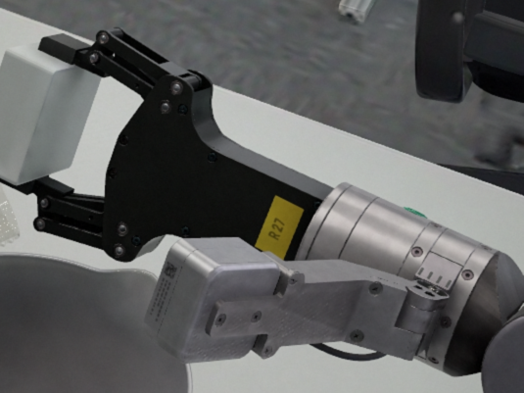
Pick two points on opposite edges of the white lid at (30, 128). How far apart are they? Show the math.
Actual size ≈ 6.0 cm
Endpoints: (12, 184), (55, 57)
Apparent size = √((55 − 12)² + (184 − 57)²) = 134 px
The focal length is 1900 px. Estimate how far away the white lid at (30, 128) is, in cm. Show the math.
Distance = focal length × actual size ÷ apparent size = 1900 × 6.0 ÷ 134 = 85.1 cm
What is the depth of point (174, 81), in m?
0.835
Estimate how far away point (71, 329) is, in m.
1.170
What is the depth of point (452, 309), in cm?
78.1
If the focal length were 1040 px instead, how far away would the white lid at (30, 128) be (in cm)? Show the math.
Distance = focal length × actual size ÷ apparent size = 1040 × 6.0 ÷ 134 = 46.6 cm
